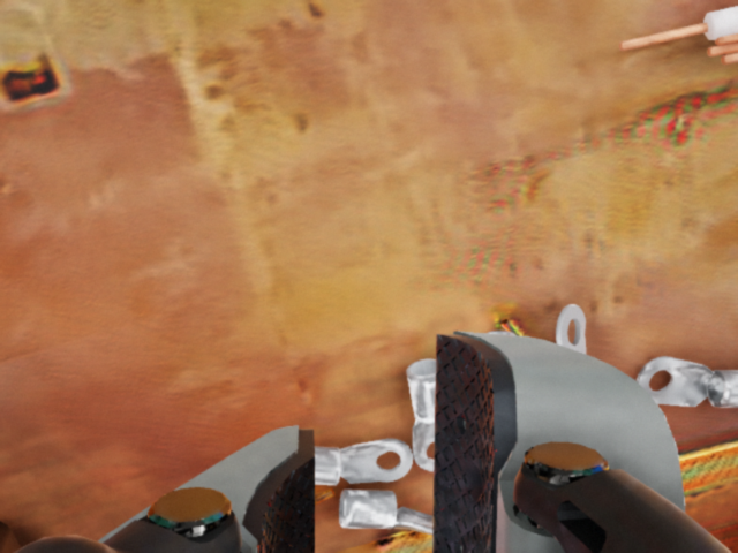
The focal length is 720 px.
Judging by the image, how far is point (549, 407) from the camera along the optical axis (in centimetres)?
8.0

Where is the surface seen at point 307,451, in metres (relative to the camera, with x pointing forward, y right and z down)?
(0.105, -0.009, 0.025)

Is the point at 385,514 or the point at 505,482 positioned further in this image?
the point at 385,514

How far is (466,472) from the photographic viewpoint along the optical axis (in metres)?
0.096

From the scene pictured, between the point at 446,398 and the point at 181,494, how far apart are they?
4.0cm

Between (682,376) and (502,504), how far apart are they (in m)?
0.142

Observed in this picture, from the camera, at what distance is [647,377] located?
7.73 inches

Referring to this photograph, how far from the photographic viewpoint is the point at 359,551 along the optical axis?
20.3 centimetres

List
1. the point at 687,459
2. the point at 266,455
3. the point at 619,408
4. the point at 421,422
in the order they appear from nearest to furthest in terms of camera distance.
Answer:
the point at 619,408 → the point at 266,455 → the point at 421,422 → the point at 687,459

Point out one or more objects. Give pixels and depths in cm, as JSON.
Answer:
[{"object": "silver ring terminal", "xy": [326, 470], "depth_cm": 18.4}, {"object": "white cable", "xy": [725, 20], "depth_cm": 15.1}]

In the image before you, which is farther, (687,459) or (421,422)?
(687,459)

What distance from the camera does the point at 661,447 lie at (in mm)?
78

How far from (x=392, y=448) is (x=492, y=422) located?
4.57 inches

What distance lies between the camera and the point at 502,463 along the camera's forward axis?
0.261ft

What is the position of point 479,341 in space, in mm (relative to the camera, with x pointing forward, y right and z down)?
(95, 14, 9)

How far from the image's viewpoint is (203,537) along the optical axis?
68mm

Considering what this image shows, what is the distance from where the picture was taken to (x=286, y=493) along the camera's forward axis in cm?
9.7

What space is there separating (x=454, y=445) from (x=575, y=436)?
0.023m
